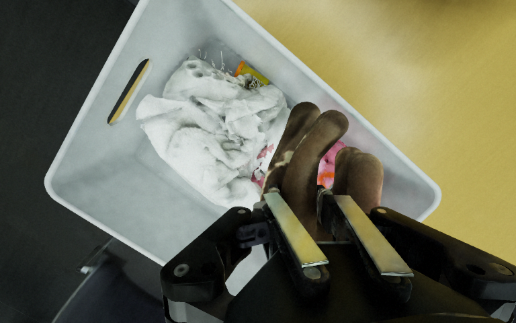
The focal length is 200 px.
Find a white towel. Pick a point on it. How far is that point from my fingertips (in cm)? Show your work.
Where the fingertips would meet: pixel (295, 195), depth ≈ 16.9 cm
White towel: pixel (220, 145), depth ≈ 29.9 cm
Ahead = object depth - fingertip depth = 29.9 - 16.9 = 13.0 cm
Right of the fingertips ≈ -8.7 cm
Down from the fingertips ≈ -5.3 cm
Total distance = √(ahead² + right² + down²) = √(13.0² + (-8.7)² + (-5.3)²) = 16.5 cm
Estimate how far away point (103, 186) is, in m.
0.287
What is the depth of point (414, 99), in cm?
35.8
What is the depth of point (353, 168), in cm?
16.2
